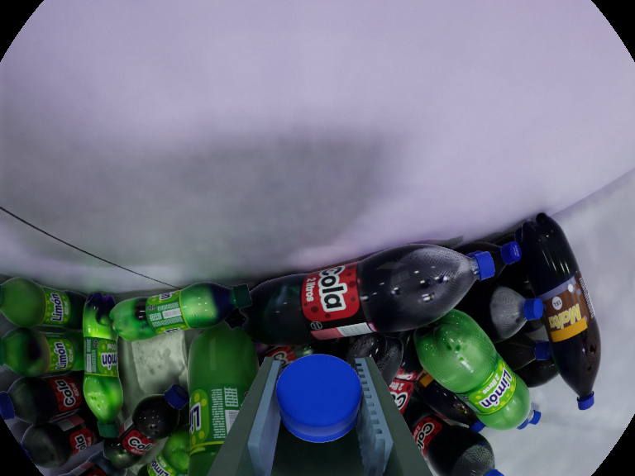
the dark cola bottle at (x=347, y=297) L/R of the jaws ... Right.
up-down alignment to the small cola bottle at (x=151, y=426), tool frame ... Down 173 mm.
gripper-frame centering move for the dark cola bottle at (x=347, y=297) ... Right 31 mm, then down 13 mm.
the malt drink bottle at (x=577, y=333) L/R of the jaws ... Right.
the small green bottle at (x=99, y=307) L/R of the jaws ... Left.
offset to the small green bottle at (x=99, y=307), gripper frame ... Left 287 mm, then down 39 mm, then forward 138 mm.
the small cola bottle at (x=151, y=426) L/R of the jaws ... Left.
